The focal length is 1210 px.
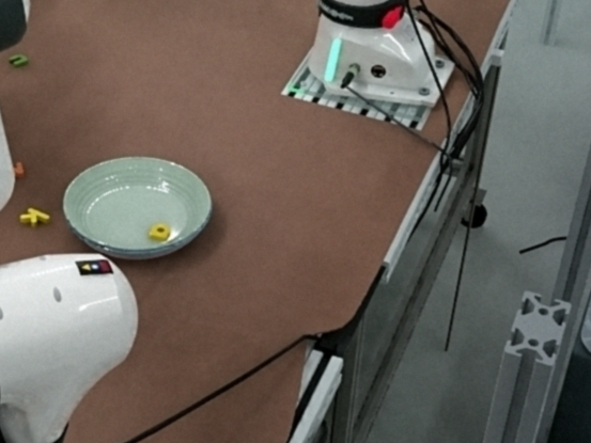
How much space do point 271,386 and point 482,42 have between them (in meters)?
0.880

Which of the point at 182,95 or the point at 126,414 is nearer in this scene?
the point at 126,414

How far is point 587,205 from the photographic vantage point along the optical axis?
65.62 inches

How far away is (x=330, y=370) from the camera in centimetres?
144.8

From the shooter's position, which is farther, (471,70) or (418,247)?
(418,247)

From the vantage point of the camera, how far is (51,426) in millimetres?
993

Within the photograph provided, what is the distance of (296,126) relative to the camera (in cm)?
183.2

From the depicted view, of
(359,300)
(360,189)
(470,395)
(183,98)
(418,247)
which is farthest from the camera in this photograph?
(418,247)

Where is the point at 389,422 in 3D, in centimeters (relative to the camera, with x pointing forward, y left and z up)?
(237.4, -18.1, -38.9)

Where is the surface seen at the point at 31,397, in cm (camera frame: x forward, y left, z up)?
(96.6, 21.2, -14.2)

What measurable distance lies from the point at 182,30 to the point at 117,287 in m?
1.128

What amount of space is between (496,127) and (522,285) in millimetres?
612

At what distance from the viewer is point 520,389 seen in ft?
3.364

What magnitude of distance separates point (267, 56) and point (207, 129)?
23.5 cm

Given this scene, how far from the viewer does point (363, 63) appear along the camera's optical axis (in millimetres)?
1877

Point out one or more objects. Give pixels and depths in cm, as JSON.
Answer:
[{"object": "green plate", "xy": [175, 201], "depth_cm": 165.3}]

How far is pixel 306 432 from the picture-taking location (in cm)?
137.2

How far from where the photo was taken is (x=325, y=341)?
147.3 cm
